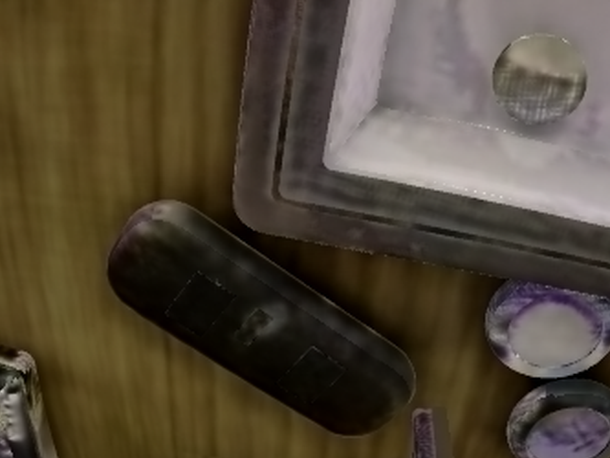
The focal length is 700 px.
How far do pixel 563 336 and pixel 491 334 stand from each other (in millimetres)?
19

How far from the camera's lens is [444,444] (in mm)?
138

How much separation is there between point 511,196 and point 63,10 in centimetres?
11.3

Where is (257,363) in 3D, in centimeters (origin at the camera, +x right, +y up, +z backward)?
(-1.3, -3.6, -18.8)

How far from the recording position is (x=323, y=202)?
146 mm

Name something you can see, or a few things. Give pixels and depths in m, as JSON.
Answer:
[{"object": "small black remote", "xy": [200, 308], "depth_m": 0.180}, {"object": "small round disc", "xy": [550, 444], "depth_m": 0.193}, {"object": "small shiny oblong block", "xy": [6, 418], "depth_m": 0.214}]

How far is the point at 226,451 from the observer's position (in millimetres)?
228

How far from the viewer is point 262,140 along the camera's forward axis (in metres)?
0.14

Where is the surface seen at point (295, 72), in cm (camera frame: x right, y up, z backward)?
(-0.2, 3.0, -13.3)

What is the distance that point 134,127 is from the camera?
173mm

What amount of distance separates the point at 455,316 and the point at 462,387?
2.7 cm

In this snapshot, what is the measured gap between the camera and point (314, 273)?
0.19m

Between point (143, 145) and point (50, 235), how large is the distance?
4.3 cm

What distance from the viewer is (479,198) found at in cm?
14.2

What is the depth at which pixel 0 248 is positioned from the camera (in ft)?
0.65
